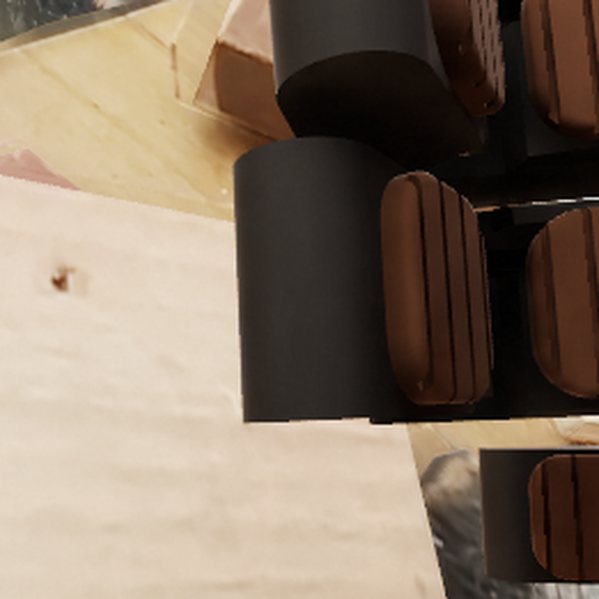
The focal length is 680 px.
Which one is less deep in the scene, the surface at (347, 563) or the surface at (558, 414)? The surface at (558, 414).
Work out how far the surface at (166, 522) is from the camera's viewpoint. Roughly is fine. 0.12 m.
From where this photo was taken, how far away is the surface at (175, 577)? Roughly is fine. 0.12 m.
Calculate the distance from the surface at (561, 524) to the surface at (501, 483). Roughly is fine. 0.01 m.
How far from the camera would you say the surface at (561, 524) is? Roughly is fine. 0.10 m.
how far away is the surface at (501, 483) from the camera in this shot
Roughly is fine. 0.10 m.
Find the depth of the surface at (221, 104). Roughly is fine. 0.24 m.
